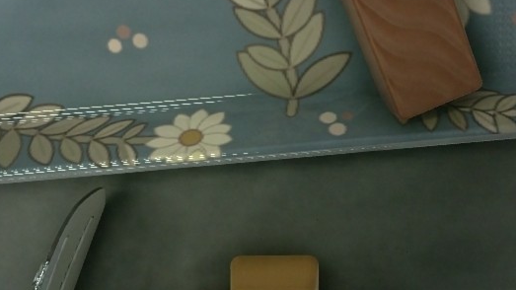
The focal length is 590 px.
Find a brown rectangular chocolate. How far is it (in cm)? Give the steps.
Location: (407, 71)
Edges: (358, 41), (454, 2)
Size in pixels = sqrt((454 - 358)**2 + (41 - 2)**2) = 104 px
Physical size ~ 2.1 cm
Depth = focal length * physical size / size in pixels = 590 * 2.1 / 104 = 11.9 cm
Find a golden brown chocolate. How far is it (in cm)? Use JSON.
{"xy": [268, 283], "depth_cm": 14.5}
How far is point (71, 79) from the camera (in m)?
0.13
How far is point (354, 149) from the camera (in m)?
0.13
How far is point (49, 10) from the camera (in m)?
0.13
